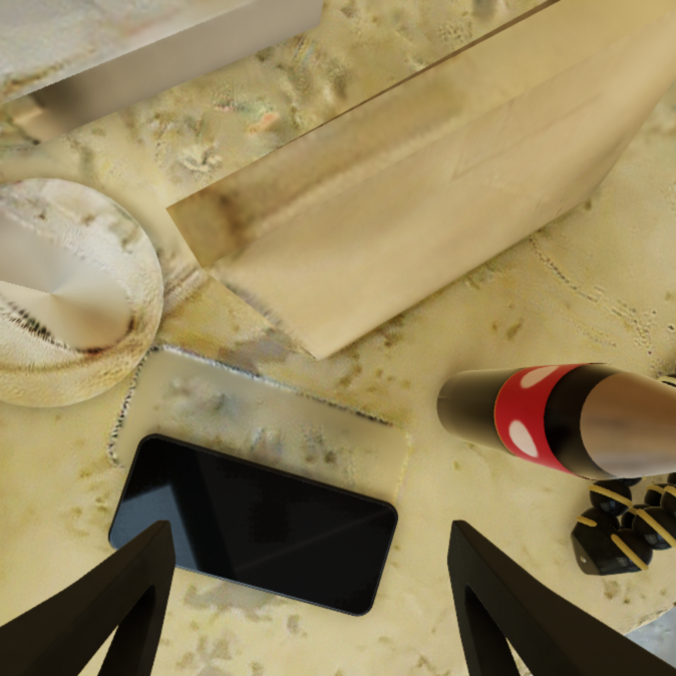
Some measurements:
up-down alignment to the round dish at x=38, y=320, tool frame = 0.6 inches down
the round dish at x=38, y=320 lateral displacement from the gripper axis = 7.0 inches left
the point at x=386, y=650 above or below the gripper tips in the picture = below
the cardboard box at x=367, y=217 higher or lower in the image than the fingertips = higher
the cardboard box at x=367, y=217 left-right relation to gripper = right
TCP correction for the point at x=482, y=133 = 2.4 inches right, 3.7 inches up
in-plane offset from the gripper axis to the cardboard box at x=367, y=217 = 0.8 inches right, 2.5 inches up
